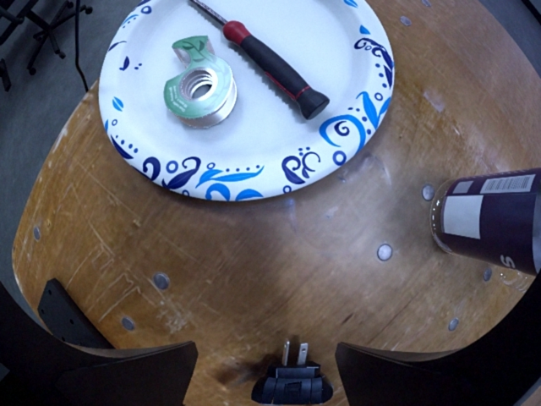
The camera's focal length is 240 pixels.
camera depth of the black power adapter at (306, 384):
14.6 centimeters
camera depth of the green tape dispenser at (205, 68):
14.9 centimeters
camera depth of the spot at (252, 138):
17.3 centimeters
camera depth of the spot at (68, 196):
17.8 centimeters
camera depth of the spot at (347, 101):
16.4 centimeters
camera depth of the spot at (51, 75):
93.7 centimeters
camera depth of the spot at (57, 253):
17.8 centimeters
